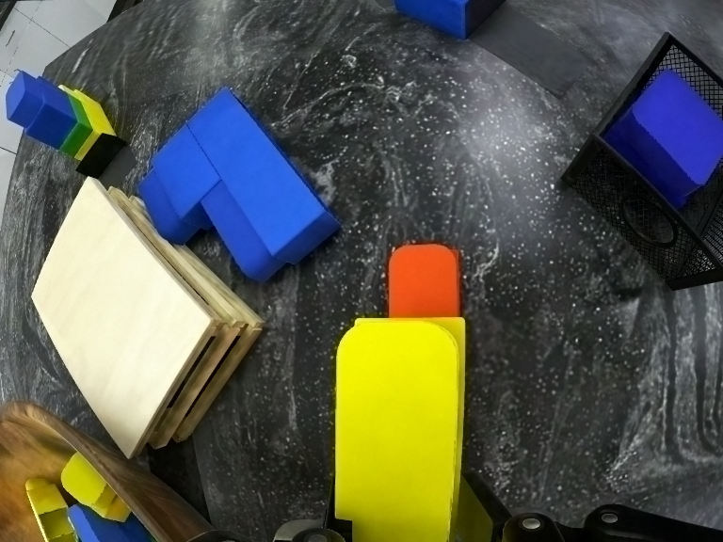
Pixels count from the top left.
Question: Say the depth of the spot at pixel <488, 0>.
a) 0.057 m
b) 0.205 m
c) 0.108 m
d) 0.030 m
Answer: b)

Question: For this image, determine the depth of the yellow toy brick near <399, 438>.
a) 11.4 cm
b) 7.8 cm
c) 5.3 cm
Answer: b)

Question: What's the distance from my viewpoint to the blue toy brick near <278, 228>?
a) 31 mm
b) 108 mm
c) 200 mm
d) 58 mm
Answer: c)

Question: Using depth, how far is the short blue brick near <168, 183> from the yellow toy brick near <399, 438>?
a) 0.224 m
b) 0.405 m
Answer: a)

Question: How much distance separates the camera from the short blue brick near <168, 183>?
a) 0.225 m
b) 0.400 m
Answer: a)

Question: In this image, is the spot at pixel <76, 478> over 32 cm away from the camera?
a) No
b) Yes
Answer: a)

